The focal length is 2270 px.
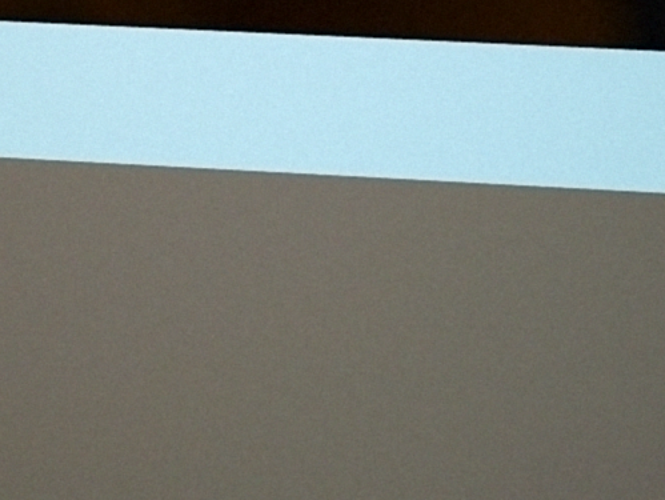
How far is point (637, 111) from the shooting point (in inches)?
63.75

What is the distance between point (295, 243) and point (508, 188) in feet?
0.524

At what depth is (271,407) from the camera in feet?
5.436

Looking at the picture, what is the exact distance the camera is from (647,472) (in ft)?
5.333

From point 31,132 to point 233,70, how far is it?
15.8 centimetres

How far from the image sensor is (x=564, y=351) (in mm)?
1630

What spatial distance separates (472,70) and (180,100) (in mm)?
214

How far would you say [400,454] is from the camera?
64.82 inches

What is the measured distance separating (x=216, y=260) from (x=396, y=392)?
0.534 ft

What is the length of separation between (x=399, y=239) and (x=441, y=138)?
7.9 cm

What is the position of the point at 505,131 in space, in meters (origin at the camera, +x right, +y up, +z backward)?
(0.124, 0.085, -1.631)

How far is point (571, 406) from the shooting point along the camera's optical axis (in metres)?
1.631

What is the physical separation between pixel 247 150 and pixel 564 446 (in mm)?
314

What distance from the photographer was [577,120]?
1624mm

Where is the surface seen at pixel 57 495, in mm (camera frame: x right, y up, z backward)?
(-203, -182, -1678)

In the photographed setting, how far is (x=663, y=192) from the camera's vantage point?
1619 millimetres

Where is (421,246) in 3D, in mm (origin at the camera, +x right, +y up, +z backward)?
(65, 3, -1640)

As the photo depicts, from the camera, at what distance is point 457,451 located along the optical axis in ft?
5.385
